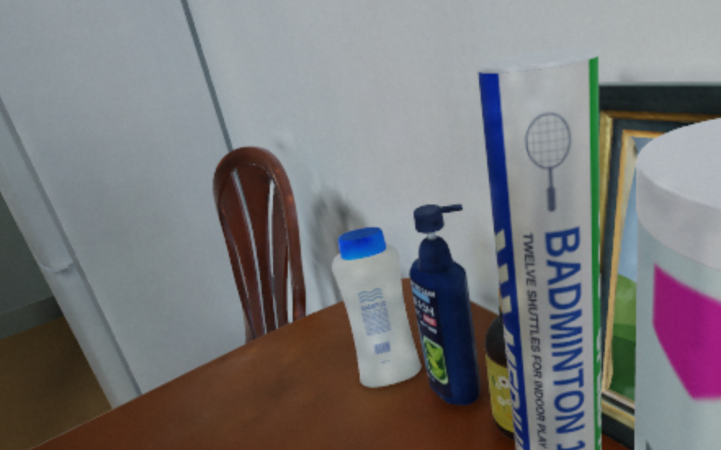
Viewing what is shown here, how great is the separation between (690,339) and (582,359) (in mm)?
268

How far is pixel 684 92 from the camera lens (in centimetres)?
36.0

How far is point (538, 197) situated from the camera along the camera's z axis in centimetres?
28.2

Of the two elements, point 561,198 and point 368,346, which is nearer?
point 561,198

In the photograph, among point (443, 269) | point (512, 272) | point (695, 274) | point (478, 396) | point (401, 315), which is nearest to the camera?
point (695, 274)

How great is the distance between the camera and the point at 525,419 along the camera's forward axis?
36.0cm

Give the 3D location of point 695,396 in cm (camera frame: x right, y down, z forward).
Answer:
(6.1, 3.1, 8.4)

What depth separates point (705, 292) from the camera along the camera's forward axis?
0.249ft

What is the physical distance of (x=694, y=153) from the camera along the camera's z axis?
92 mm

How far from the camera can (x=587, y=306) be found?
1.018 ft

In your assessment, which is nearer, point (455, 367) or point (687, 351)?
point (687, 351)

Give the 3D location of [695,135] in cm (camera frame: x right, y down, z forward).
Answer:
(7.3, -2.0, 10.2)

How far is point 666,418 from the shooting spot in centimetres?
9.4

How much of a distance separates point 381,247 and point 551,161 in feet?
1.14

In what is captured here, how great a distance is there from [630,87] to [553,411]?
26.7 centimetres

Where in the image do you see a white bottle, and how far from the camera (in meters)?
(367, 249), 0.597 meters

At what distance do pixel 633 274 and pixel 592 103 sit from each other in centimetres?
24.7

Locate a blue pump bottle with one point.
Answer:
[448,380]

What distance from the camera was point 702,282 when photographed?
0.08 meters
